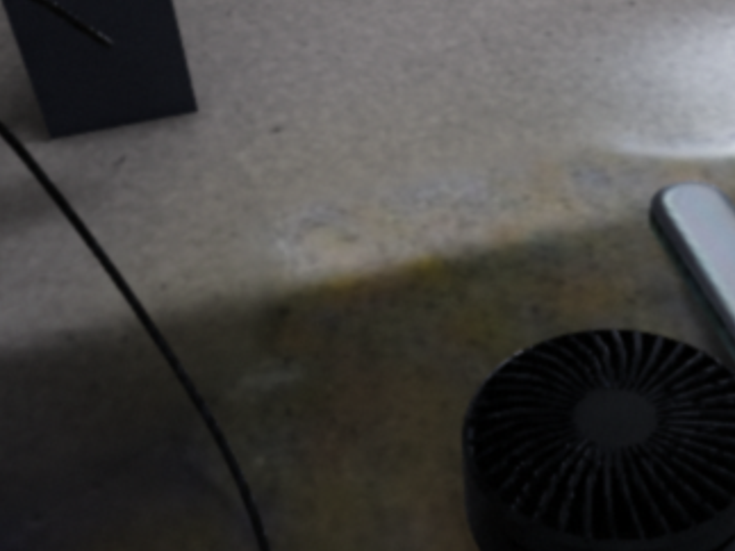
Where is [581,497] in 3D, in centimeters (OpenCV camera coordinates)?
(14.2, 14.7, 76.1)

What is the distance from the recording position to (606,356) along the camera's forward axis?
0.816 m

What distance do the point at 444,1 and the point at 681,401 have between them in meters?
0.635

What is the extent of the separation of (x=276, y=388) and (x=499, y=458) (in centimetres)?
21.4

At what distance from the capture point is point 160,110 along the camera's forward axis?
1167mm

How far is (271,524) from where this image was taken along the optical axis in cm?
83.8

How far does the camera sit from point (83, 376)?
951 mm

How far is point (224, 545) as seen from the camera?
83.0cm

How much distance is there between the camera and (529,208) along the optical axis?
1.048 metres

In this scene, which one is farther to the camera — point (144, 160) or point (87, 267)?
point (144, 160)

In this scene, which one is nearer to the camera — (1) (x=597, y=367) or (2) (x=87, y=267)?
(1) (x=597, y=367)

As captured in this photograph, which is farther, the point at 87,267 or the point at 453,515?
the point at 87,267

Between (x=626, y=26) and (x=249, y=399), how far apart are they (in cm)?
60.6

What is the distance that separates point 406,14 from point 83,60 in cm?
35.4

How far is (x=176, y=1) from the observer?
4.340 ft

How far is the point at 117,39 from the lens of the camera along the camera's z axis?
1104mm

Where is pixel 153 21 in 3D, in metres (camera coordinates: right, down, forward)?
(-0.192, -0.230, 1.099)
